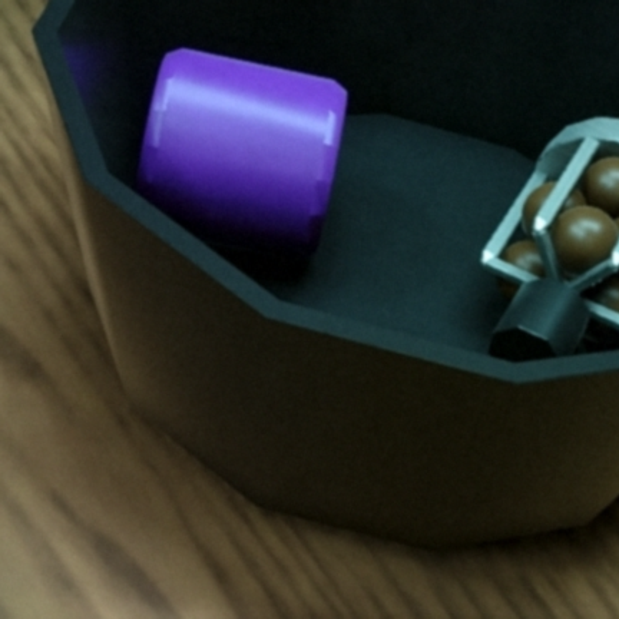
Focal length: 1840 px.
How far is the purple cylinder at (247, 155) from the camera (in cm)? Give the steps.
Physical span ≈ 3.0 cm
Edges: (144, 135), (333, 173)
Apparent span = √((333 − 144)² + (173 − 135)²) = 193 px
Depth = focal length × physical span / apparent span = 1840 × 3.0 / 193 = 28.6 cm
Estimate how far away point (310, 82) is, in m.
0.30
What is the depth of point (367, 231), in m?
0.32
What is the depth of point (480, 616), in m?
0.27
